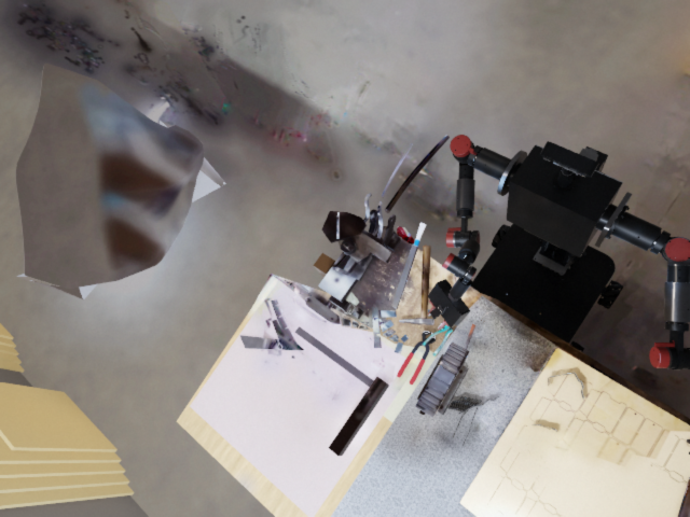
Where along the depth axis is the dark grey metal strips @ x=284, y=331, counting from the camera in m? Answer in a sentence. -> Measured from the camera, the dark grey metal strips @ x=284, y=331 are 2.05 m away.
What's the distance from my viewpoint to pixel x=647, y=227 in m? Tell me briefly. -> The camera sees pixel x=647, y=227 at a depth of 1.52 m.
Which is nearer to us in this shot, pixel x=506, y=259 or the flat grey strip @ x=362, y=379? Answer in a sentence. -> Of pixel x=506, y=259 and the flat grey strip @ x=362, y=379, nearest the camera position is the flat grey strip @ x=362, y=379.
